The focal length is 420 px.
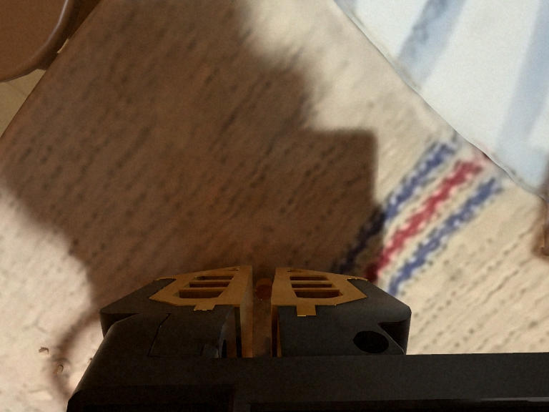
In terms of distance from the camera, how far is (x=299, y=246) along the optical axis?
146mm

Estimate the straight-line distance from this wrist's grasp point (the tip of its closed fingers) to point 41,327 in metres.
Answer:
0.087

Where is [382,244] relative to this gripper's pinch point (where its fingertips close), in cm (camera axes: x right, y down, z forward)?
(4.1, -1.5, 0.1)

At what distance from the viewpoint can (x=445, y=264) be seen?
148mm

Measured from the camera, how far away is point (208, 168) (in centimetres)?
13.7

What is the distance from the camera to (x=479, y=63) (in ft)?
0.424

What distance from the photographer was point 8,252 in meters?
0.148

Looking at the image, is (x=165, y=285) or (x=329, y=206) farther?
(x=329, y=206)

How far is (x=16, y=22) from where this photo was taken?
0.440 metres

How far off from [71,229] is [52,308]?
0.034 metres

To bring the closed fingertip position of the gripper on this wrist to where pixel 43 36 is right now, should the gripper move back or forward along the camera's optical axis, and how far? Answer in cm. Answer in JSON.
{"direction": "forward", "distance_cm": 29.9}

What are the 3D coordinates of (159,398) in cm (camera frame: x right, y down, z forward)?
(-1.6, 2.6, 5.6)

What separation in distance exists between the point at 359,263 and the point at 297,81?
2.61 inches

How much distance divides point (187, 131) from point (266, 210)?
37mm

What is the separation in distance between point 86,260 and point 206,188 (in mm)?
52

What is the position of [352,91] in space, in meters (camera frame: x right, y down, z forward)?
(0.024, -0.035, 0.129)

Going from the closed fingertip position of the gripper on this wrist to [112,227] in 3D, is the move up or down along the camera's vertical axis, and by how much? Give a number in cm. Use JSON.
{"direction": "up", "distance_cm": 2.1}

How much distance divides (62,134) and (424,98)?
0.117 metres

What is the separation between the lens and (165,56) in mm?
127

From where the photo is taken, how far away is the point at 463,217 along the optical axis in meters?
0.142

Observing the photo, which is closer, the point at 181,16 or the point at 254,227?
the point at 181,16

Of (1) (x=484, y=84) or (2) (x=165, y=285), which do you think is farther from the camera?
(1) (x=484, y=84)

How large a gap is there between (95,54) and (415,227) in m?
0.118

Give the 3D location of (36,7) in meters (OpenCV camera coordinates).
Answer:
(-0.248, -0.207, 0.435)

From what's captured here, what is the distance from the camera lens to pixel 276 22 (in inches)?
4.86
